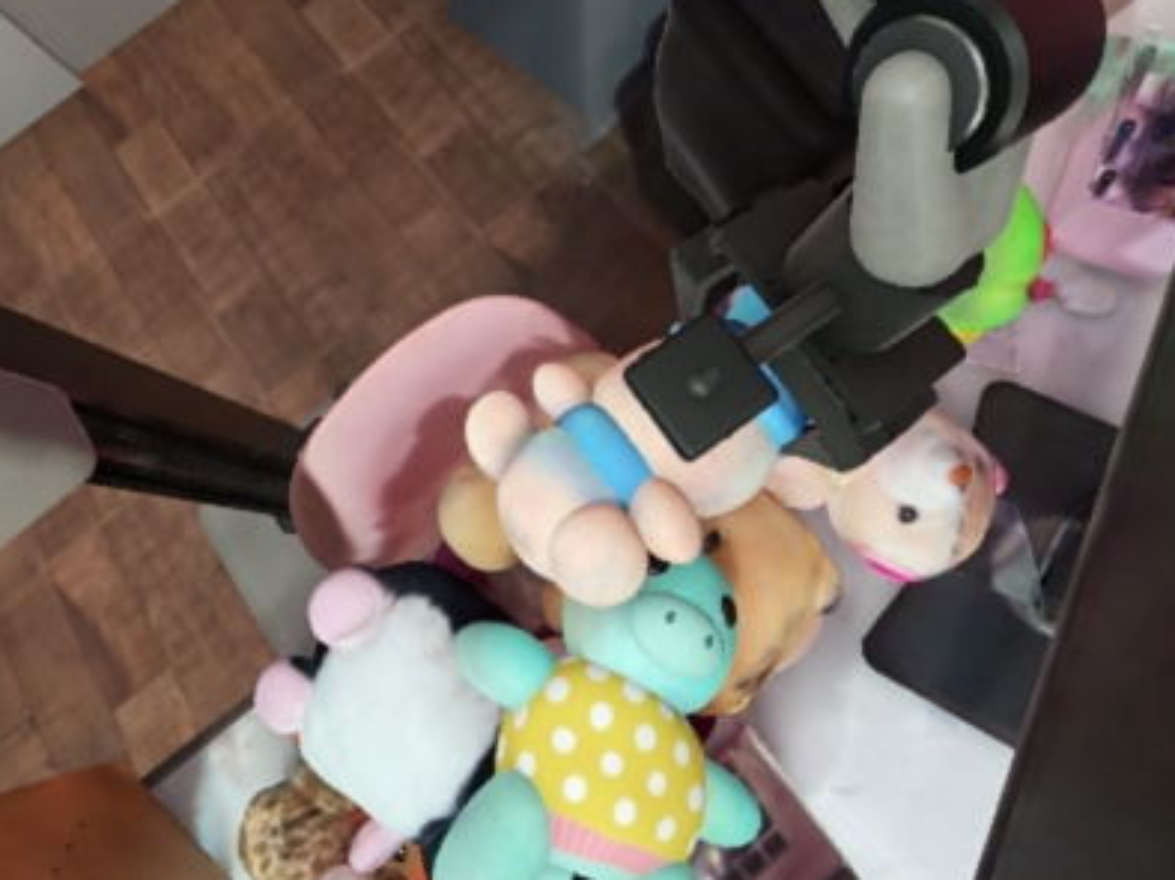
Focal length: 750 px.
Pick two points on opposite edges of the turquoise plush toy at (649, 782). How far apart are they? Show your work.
Physical span: about 12.9 cm
Edge pixels: (495, 769), (750, 792)
Span in the image = sqrt((750 - 495)^2 + (792 - 769)^2) = 256 px
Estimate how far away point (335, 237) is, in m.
1.674
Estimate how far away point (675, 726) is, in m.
0.348
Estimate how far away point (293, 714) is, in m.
0.448
